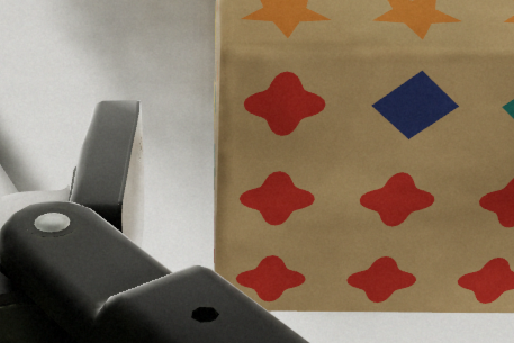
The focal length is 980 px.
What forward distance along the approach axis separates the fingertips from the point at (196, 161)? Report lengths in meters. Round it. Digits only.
0.06
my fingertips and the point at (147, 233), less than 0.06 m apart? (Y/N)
N
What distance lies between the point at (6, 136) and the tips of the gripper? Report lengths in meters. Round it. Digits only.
0.09
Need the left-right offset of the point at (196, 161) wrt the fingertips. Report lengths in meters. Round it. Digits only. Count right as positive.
-0.03
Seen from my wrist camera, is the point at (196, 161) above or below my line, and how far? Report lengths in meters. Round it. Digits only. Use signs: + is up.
-0.03
